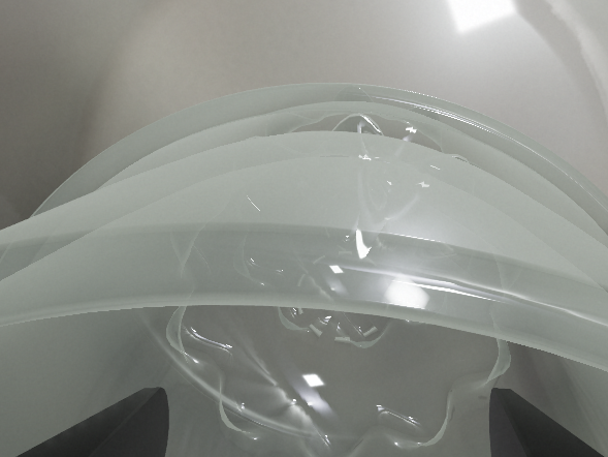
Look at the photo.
Looking through the camera, pixel x=88, y=450 is about 7.0 cm away.
Pixel x=492, y=437 appears at a camera distance of 8.7 cm.
Seen from the camera, pixel x=131, y=420 lies at a depth of 7.9 cm.
In camera coordinates, pixel x=526, y=423 has a depth of 7.4 cm.
In this image, the depth of pixel x=163, y=415 is roughly 9.0 cm.
The depth of pixel x=150, y=425 is 8.5 cm.
